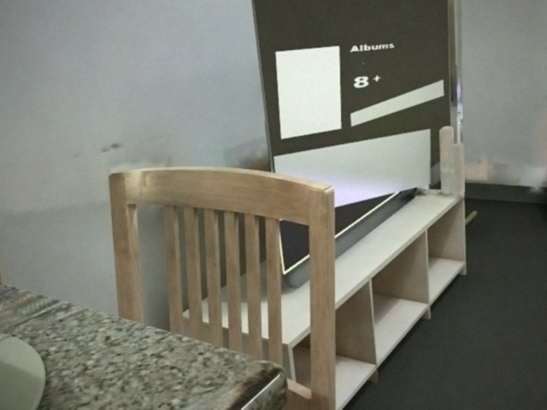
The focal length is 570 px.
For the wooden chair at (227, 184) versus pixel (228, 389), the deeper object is the wooden chair at (227, 184).
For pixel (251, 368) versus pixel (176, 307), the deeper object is pixel (176, 307).
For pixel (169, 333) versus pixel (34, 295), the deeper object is pixel (34, 295).
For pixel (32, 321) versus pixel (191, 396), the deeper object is pixel (32, 321).
